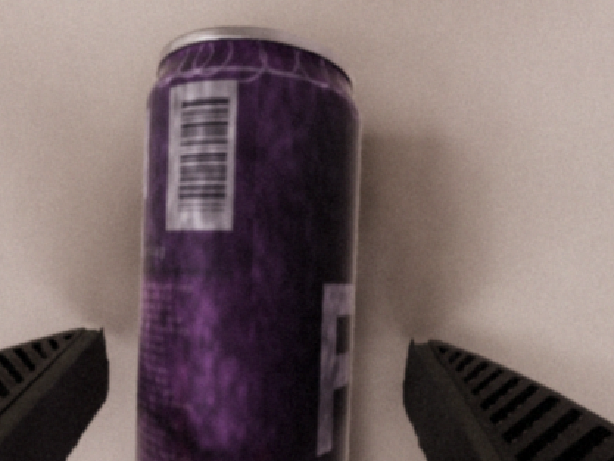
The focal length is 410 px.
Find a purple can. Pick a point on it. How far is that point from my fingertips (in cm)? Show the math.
Where the fingertips would meet: pixel (258, 367), depth ≈ 12.2 cm
Purple can: pixel (270, 249), depth ≈ 8.7 cm
Ahead = object depth - fingertip depth = 8.7 - 12.2 = -3.5 cm
Right of the fingertips ≈ 0.6 cm
Down from the fingertips ≈ -3.1 cm
Distance = √(ahead² + right² + down²) = √((-3.5)² + 0.6² + (-3.1)²) = 4.7 cm
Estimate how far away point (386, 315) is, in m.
0.145
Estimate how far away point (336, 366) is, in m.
0.098
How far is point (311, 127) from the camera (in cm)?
8.9
